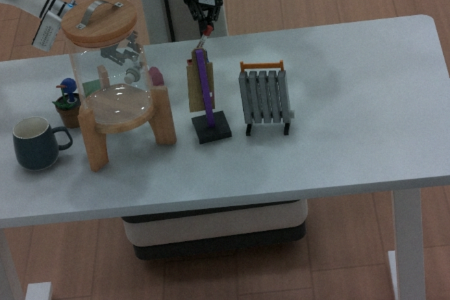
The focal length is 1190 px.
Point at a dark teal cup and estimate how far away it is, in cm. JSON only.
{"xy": [27, 135], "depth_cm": 253.5}
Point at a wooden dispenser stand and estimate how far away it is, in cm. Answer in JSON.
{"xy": [161, 120], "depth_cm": 247.2}
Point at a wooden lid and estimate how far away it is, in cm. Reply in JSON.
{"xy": [96, 19], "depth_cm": 234.2}
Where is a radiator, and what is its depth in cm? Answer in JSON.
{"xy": [252, 96], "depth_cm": 245.3}
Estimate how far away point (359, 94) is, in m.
2.55
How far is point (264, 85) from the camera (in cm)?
243.1
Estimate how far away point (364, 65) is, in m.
2.64
